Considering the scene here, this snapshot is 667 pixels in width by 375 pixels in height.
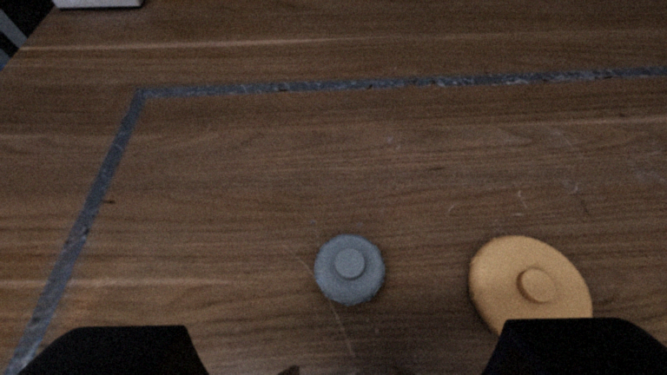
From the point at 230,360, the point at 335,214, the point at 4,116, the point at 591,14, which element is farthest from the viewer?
the point at 591,14

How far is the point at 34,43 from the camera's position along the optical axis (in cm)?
45.5

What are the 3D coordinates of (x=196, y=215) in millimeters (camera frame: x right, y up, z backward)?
(-137, -28, -303)

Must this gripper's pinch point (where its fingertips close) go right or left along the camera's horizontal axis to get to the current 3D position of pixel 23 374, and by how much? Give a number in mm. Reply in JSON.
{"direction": "left", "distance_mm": 46}

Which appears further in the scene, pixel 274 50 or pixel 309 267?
pixel 274 50

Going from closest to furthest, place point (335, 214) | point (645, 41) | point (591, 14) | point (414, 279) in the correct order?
point (414, 279), point (335, 214), point (645, 41), point (591, 14)

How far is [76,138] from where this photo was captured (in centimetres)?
35.8

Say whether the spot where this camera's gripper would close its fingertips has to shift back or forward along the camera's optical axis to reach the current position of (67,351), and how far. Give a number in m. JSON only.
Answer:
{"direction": "back", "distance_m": 0.099}

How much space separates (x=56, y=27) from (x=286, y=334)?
59.1cm

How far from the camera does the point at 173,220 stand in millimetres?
301

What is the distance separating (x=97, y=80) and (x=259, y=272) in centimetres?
36.4

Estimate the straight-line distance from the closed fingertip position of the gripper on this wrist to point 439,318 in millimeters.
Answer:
137

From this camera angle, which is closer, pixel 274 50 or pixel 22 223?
pixel 22 223

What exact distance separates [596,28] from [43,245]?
2.425 ft

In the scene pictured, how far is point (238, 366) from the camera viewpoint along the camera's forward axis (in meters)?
0.236

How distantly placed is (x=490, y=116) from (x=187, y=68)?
1.320 ft

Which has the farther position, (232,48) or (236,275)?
(232,48)

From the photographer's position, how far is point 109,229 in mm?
297

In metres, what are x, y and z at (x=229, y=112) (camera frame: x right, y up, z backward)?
(-0.129, 0.093, -0.374)

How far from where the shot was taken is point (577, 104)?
0.366 m

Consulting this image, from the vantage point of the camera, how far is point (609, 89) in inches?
14.86

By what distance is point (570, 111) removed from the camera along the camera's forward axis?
0.361 metres

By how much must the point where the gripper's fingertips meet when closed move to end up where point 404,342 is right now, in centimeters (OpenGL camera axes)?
(5.2, -3.7, -10.0)

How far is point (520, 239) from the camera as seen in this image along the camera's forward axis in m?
0.264

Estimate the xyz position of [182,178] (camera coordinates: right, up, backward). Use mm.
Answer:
(-163, 10, -326)

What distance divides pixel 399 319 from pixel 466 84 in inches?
11.90

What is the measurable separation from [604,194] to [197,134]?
44.3cm
